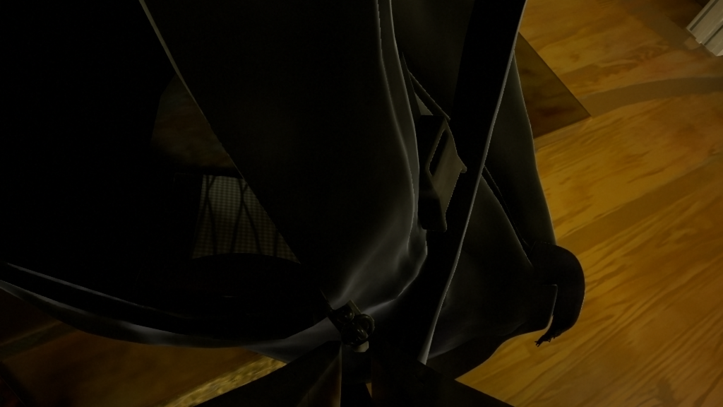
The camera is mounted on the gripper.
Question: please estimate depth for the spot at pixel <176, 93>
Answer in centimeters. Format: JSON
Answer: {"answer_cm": 37.4}

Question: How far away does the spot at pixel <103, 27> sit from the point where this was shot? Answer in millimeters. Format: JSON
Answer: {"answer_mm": 293}

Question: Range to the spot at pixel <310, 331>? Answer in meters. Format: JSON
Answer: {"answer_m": 0.199}

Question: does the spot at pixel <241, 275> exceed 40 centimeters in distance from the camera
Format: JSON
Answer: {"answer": false}

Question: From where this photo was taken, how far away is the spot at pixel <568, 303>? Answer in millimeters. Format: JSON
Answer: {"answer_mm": 341}

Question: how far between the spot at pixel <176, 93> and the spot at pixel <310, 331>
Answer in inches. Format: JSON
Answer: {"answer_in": 9.2}

